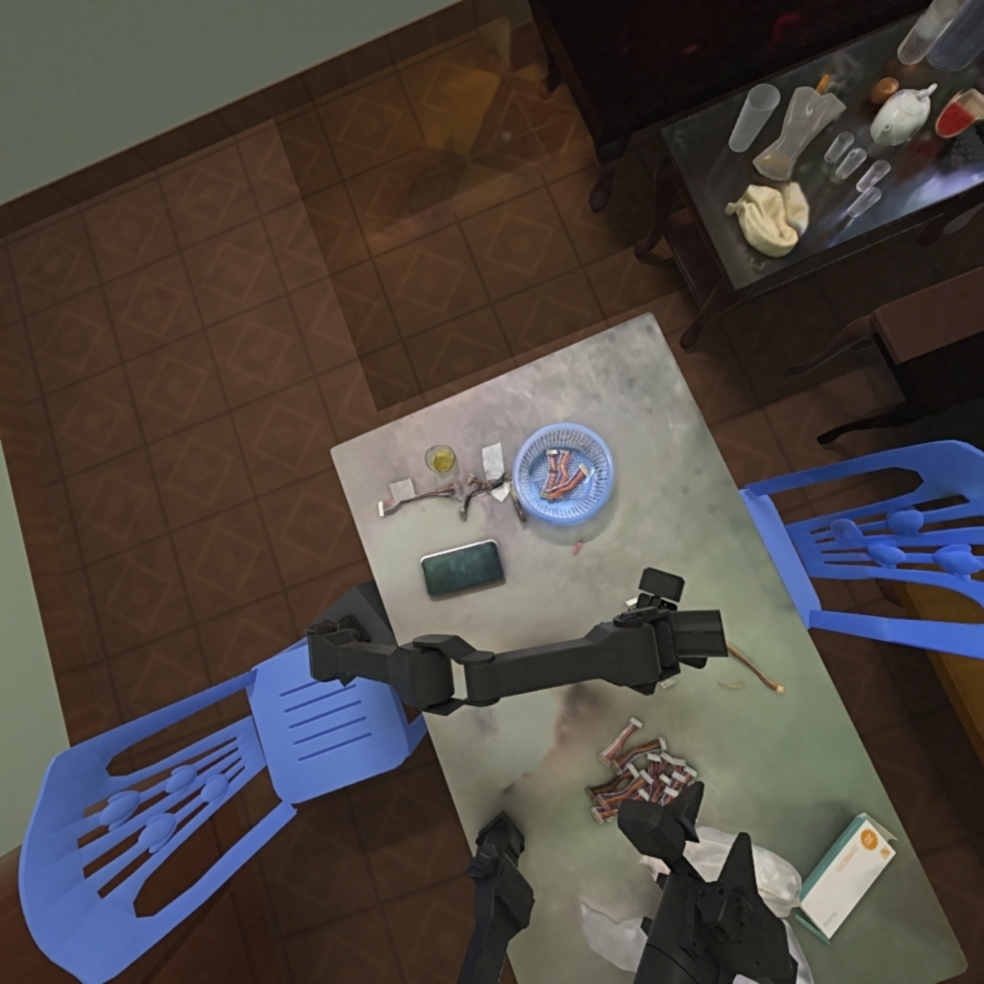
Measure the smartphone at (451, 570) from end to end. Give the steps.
Actual span ≈ 15.7 cm
Opposite edges: (423, 577), (501, 558)
Span in the image = sqrt((501 - 423)^2 + (577 - 558)^2) = 80 px
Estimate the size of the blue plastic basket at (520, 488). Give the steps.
Actual span ≈ 19.3 cm
Opposite edges: (563, 422), (563, 525)
Span in the image = 525 - 422 = 103 px
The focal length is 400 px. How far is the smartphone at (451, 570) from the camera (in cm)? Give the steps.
Distance = focal length * actual span / span in the image = 400 * 15.7 / 80 = 78.5 cm
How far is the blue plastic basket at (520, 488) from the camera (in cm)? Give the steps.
Distance = focal length * actual span / span in the image = 400 * 19.3 / 103 = 75.0 cm
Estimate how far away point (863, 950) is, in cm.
67.7
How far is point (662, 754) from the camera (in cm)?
72.8
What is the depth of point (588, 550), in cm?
78.0
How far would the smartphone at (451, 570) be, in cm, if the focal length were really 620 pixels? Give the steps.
Distance = focal length * actual span / span in the image = 620 * 15.7 / 80 = 121.7 cm
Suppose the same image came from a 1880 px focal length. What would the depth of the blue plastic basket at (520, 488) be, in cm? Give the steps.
Distance = focal length * actual span / span in the image = 1880 * 19.3 / 103 = 352.3 cm
